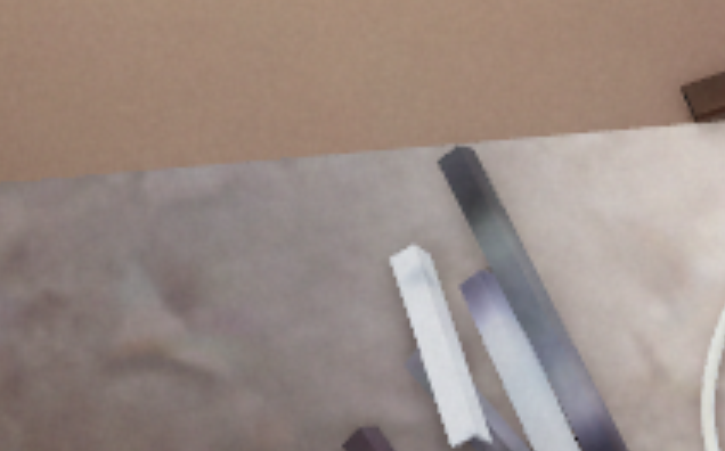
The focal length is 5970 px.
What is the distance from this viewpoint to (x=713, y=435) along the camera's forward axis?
4487 mm

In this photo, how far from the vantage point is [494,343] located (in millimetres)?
4529

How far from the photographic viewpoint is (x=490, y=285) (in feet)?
14.912

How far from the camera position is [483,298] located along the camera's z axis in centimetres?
453.9

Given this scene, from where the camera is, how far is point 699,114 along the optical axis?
4.610 metres

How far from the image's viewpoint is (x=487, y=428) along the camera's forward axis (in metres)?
4.483

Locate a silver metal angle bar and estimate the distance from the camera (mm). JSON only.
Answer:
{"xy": [487, 295], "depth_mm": 4537}
